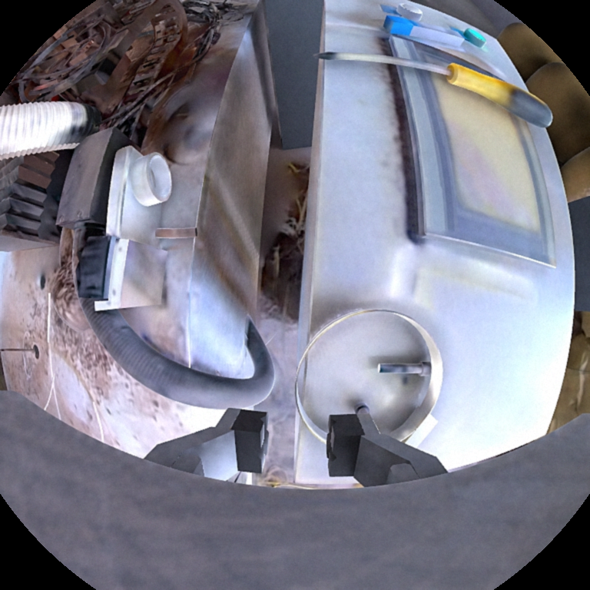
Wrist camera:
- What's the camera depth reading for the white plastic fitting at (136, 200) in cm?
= 25.3
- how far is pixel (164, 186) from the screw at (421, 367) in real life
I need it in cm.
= 37.0
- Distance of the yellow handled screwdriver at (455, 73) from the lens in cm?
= 9.8
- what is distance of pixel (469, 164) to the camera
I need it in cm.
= 11.5
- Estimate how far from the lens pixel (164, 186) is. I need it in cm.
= 29.6
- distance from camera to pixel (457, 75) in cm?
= 9.9
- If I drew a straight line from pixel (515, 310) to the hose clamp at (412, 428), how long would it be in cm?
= 11.0
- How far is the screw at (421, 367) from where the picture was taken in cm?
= 11.7
